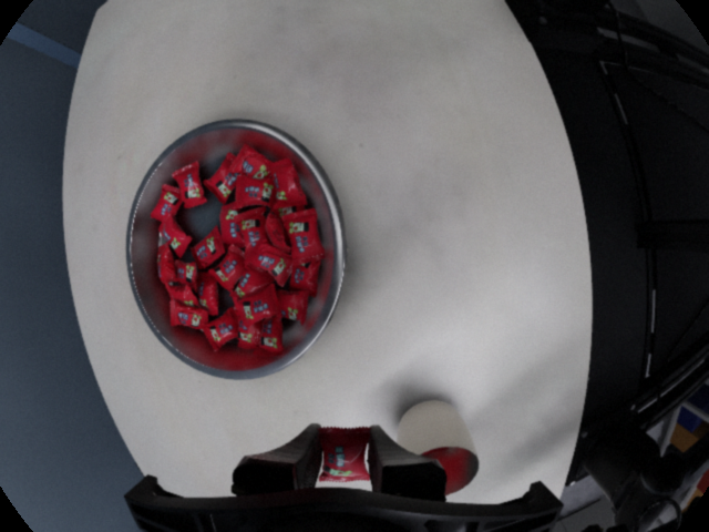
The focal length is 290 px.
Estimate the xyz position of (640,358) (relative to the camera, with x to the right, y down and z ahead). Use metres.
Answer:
(0.399, 0.129, 0.242)

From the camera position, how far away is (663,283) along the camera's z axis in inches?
9.63

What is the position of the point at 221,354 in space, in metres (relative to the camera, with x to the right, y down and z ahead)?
(-0.130, 0.085, 0.250)

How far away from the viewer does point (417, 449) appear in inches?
7.36

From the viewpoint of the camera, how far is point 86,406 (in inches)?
17.12

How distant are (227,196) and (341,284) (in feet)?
0.46

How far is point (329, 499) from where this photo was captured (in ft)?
0.20

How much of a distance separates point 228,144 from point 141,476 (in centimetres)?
91.9

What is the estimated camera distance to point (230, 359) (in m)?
0.24

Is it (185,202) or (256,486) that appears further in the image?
(185,202)

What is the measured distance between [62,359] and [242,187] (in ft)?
2.26

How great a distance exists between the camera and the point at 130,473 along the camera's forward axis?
1.556ft

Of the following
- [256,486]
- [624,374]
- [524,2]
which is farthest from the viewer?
[624,374]

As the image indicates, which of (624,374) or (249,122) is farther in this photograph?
(624,374)

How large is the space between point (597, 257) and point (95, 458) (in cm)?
105.9

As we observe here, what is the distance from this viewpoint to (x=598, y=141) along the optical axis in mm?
228

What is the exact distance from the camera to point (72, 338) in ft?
1.49

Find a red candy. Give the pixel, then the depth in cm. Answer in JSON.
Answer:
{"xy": [335, 440], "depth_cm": 13.7}
